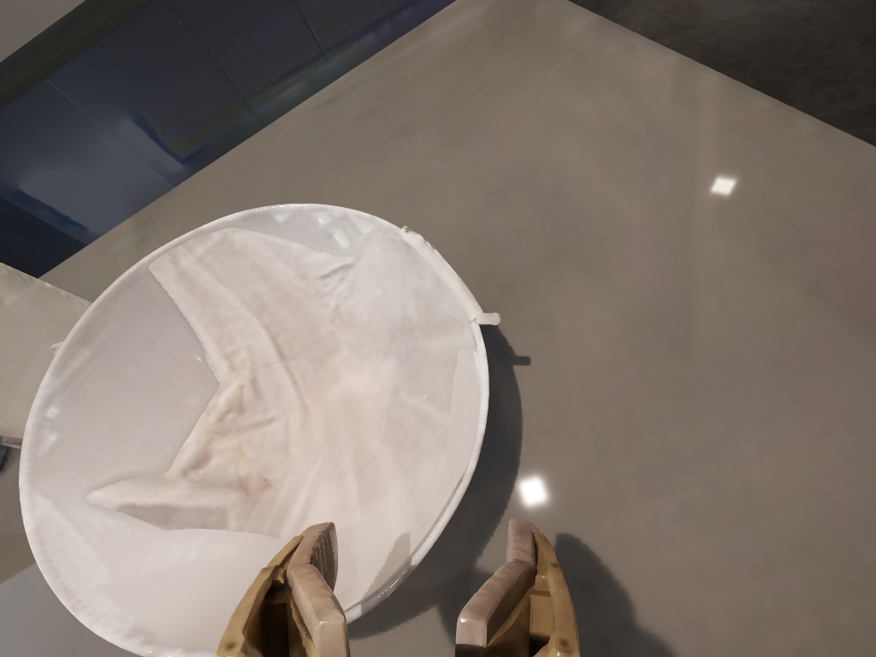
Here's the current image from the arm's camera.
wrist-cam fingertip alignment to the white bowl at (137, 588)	17.8 cm left / 5.7 cm down
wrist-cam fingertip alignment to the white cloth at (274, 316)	15.1 cm left / 11.3 cm up
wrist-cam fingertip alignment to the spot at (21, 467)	26.3 cm left / 1.3 cm up
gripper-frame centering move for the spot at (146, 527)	19.9 cm left / 3.8 cm down
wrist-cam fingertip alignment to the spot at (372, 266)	5.1 cm left / 15.7 cm up
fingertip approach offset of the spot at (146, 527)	8.0 cm
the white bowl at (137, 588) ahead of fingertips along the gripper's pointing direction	4.4 cm
